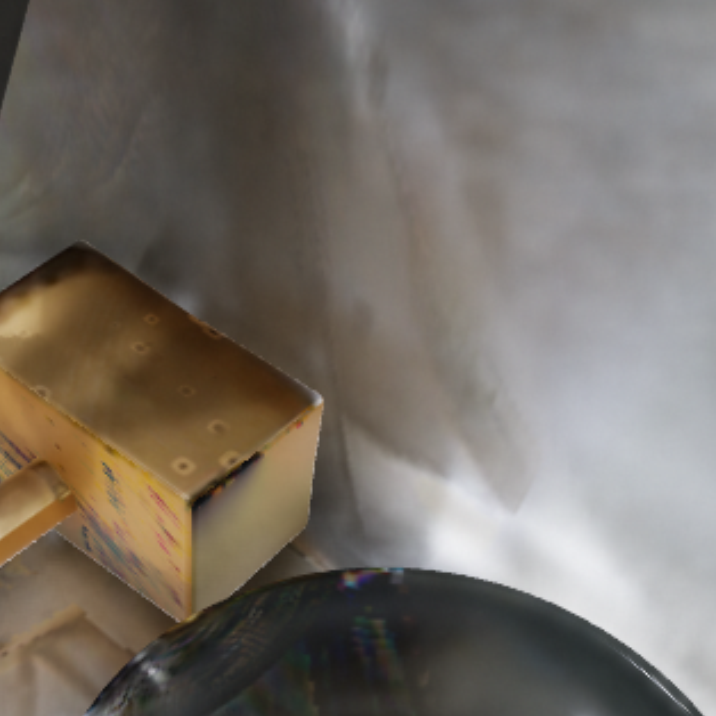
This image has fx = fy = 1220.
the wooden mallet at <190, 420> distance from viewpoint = 24 cm.
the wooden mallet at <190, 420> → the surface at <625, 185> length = 9 cm.
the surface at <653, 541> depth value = 26 cm.
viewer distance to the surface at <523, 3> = 22 cm.
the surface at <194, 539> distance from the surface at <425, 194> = 9 cm.
